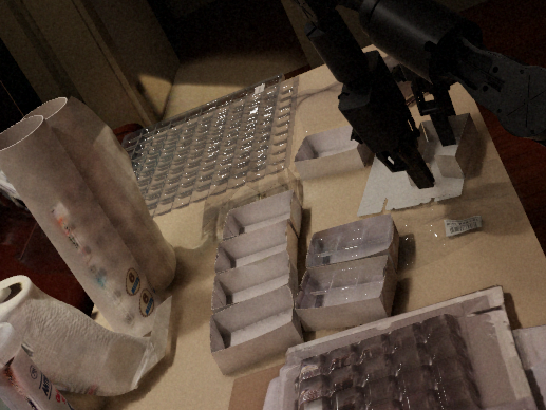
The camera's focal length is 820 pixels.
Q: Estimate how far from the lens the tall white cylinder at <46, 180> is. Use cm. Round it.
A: About 113 centimetres
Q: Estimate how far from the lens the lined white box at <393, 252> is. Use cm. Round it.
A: About 112 centimetres
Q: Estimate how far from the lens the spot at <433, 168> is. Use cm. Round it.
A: About 130 centimetres
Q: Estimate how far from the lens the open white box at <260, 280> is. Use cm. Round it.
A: About 124 centimetres
